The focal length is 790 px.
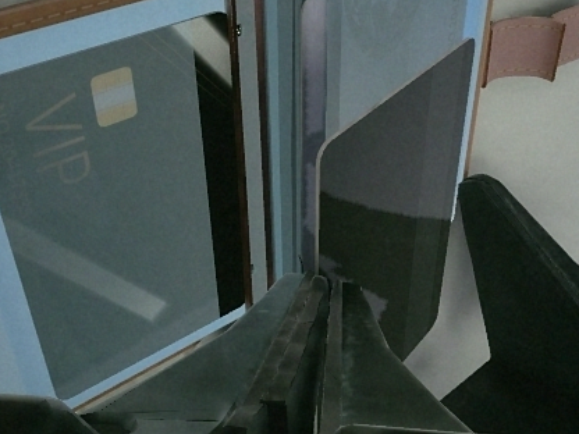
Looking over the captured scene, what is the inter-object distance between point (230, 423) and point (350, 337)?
3.6 cm

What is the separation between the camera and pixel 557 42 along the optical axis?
0.234 meters

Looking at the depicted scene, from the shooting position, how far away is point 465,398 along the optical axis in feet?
0.920

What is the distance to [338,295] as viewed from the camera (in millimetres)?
135

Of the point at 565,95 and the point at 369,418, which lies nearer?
the point at 369,418

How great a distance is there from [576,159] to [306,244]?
0.162 meters

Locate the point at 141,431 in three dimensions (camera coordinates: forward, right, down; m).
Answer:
(0.074, -0.013, 0.020)

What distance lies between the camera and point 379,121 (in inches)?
5.46

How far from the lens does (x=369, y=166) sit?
14.3 centimetres

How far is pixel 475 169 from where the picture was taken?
0.883 ft

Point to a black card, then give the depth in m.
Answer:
[393,184], 0.154 m

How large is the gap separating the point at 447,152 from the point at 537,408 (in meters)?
0.136

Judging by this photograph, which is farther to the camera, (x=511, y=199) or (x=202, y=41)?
(x=511, y=199)

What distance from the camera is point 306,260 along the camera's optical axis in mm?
210

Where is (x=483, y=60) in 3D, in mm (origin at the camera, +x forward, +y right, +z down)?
(233, 59, -47)

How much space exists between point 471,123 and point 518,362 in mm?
93

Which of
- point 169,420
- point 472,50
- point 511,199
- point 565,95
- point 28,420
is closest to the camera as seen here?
point 28,420

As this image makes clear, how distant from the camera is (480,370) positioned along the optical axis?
291 millimetres
